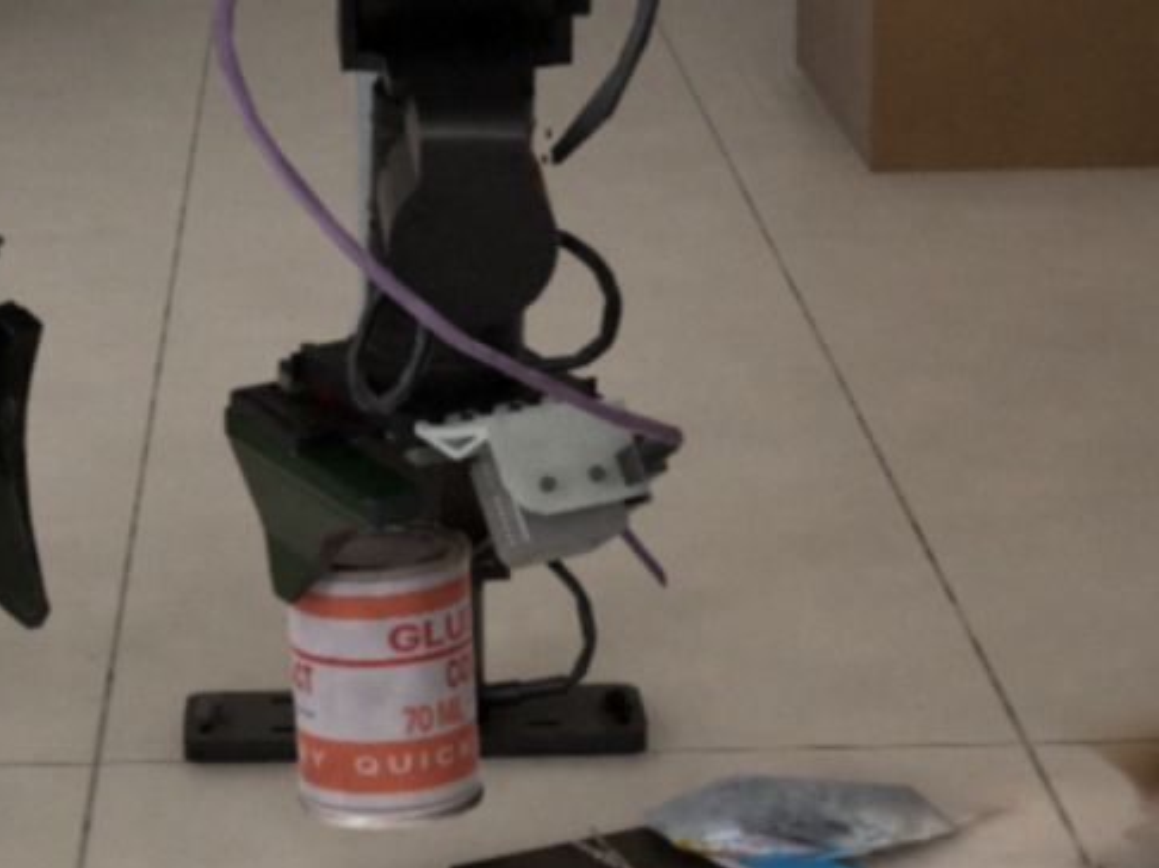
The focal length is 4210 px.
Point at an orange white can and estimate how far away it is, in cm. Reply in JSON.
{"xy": [389, 749], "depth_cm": 156.3}
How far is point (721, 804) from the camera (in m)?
1.689
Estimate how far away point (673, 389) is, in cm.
244.0
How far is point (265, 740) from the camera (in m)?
1.798
